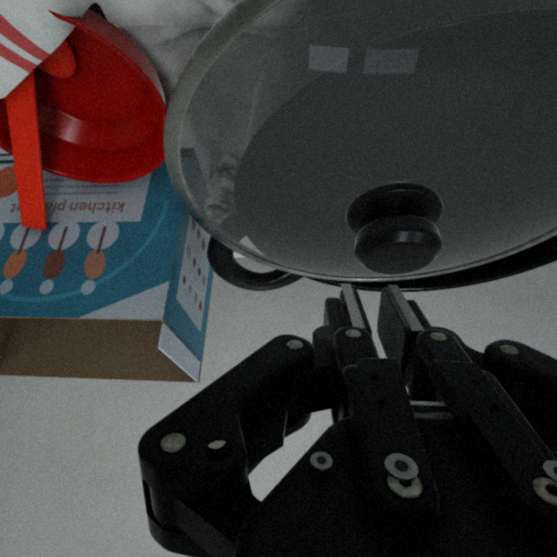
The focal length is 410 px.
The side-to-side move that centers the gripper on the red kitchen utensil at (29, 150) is 23.0 centimeters to the left.
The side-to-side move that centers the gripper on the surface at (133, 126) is 16.9 centimeters to the left.
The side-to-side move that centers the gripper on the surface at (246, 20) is 5.2 centimeters to the left.
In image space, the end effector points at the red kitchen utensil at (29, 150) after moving up.
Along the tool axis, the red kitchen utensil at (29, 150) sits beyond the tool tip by 14.9 centimeters.
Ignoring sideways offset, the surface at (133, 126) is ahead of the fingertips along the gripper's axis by 20.6 centimeters.
